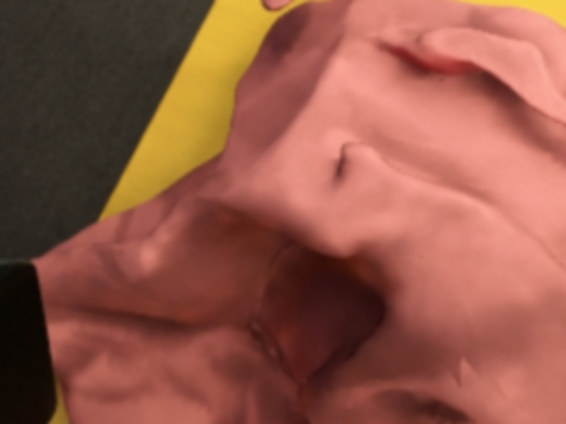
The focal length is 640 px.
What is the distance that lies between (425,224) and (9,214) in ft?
3.170

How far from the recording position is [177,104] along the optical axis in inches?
9.17

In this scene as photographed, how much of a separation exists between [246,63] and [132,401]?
0.123 metres

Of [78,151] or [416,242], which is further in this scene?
[78,151]

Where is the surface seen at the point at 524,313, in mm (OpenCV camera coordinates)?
(33, 14, 86)

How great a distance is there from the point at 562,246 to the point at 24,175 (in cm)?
98.9

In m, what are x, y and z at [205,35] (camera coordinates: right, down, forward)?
(-0.029, -0.066, 0.242)

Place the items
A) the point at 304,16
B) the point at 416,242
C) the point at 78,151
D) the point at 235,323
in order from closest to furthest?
1. the point at 416,242
2. the point at 235,323
3. the point at 304,16
4. the point at 78,151

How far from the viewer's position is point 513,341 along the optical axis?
87mm

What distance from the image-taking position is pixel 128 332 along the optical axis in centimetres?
18.3

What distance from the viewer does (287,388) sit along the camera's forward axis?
17.3cm

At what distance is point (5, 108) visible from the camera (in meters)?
1.017

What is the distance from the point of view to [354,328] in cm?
11.6

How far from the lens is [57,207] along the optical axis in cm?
97.6

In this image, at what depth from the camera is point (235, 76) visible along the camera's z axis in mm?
238

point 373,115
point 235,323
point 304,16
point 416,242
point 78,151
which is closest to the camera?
point 416,242

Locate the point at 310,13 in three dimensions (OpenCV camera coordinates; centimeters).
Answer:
(0.9, -6.1, 19.4)

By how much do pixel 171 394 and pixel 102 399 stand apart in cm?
1.9

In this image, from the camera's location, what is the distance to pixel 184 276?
0.462 ft

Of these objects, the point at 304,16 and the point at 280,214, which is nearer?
the point at 280,214

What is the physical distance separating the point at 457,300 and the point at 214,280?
6.9 cm

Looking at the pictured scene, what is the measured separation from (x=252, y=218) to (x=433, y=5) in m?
0.073
